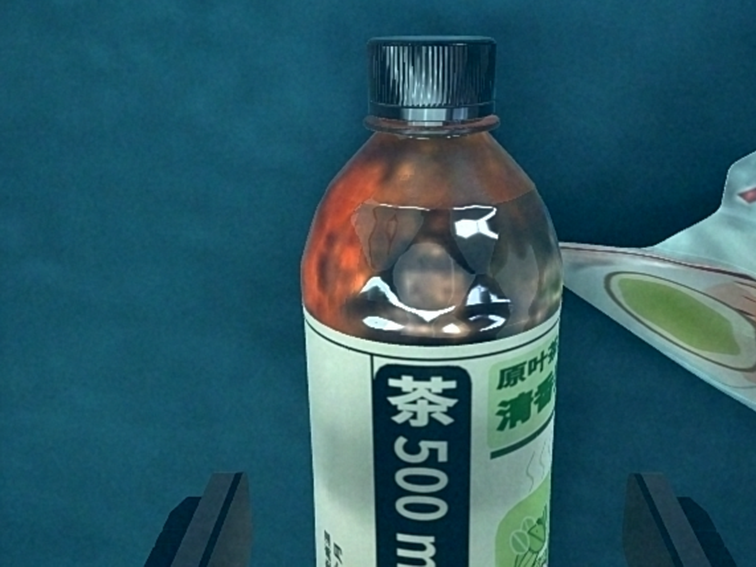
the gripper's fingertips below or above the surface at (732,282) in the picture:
below
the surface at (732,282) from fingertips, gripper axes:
6.9cm right, 4.6cm up, 1.5cm forward
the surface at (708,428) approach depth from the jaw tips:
6.4cm
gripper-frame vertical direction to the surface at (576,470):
down
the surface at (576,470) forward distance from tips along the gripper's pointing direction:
6.4cm
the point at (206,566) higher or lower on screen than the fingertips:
lower
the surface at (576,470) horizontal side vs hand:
right
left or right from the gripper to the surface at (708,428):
right
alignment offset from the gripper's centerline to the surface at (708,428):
9.0cm right, 2.4cm down
